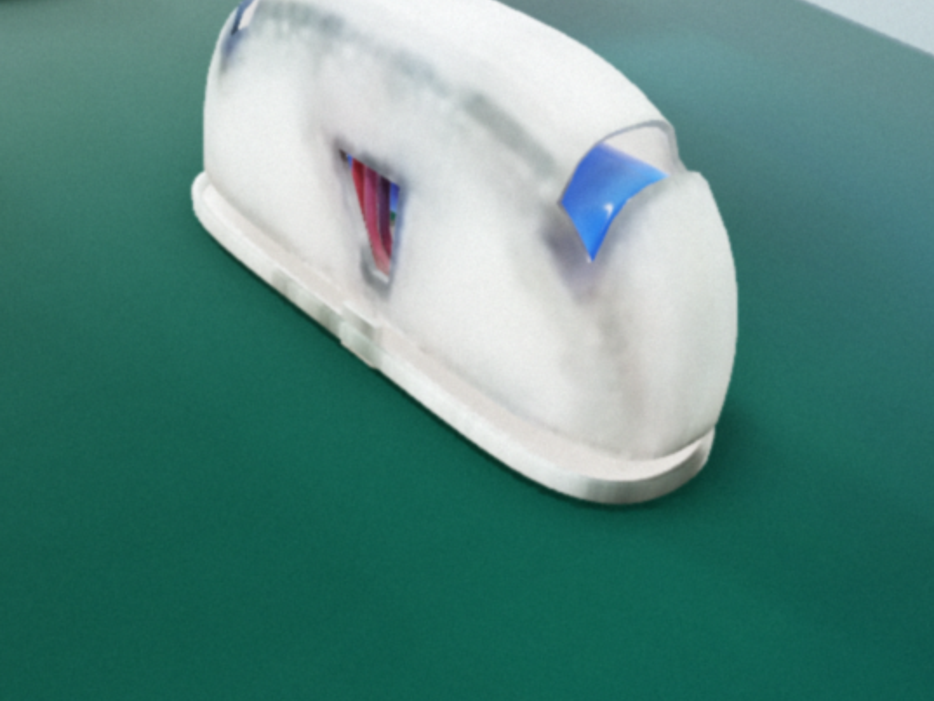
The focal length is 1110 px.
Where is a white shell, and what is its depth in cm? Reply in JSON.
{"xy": [541, 200], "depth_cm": 12.3}
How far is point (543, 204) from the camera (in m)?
0.123
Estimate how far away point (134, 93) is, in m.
0.214
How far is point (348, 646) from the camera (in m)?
0.115
